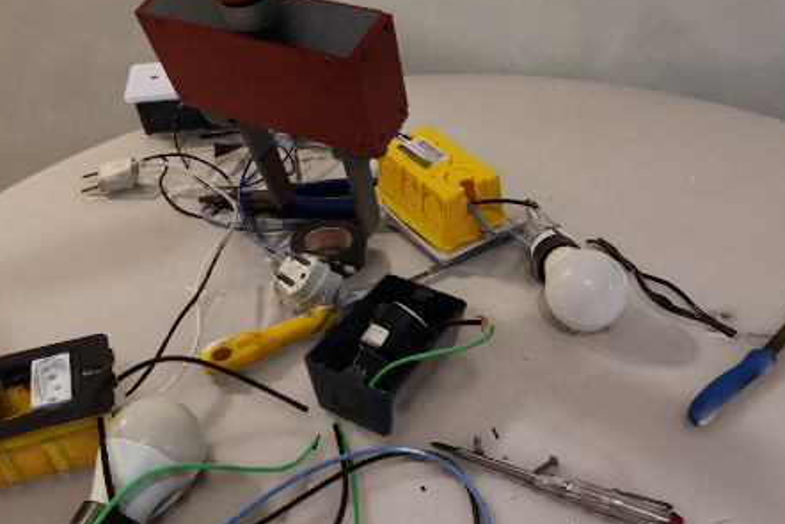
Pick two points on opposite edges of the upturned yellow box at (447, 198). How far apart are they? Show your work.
Physical size ≈ 8.3 cm
Edges: (417, 239), (477, 159)
Size in the image = √((477 − 417)² + (239 − 159)²) = 100 px
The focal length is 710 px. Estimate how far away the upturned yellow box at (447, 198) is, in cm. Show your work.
Distance from the camera = focal length × physical size / size in the image = 710 × 8.3 / 100 = 58.9 cm
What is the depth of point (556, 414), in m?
0.48
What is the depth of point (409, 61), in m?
0.92
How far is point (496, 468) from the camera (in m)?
0.44
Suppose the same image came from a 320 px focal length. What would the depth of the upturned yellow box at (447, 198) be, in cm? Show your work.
Distance from the camera = focal length × physical size / size in the image = 320 × 8.3 / 100 = 26.6 cm
